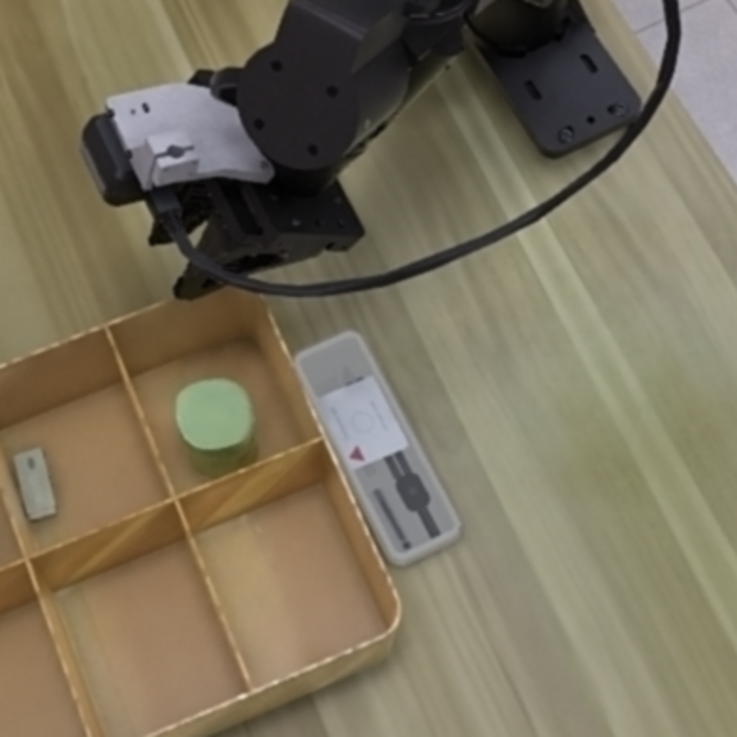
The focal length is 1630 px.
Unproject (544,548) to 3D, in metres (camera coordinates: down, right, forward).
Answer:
(0.099, 0.097, 0.922)

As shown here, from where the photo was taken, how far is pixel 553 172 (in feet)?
3.305

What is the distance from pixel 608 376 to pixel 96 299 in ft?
1.001

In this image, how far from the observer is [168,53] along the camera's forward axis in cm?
103.7

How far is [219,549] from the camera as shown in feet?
3.006

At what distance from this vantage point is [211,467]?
91.0 cm

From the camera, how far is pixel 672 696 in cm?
89.4

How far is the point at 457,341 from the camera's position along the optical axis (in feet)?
3.170

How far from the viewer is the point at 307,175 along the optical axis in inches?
30.57

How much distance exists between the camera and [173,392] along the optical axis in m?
0.950

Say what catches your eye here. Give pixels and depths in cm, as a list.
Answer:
- small grey eraser (40,484): 91.9 cm

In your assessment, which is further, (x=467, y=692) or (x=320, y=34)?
(x=467, y=692)

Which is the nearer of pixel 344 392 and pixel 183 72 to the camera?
pixel 344 392

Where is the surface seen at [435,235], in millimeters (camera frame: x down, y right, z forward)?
(-80, 40, 991)

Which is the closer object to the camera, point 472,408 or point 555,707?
point 555,707

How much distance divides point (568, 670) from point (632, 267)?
24.3 centimetres

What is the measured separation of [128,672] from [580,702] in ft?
0.794

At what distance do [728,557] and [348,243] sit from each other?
289mm
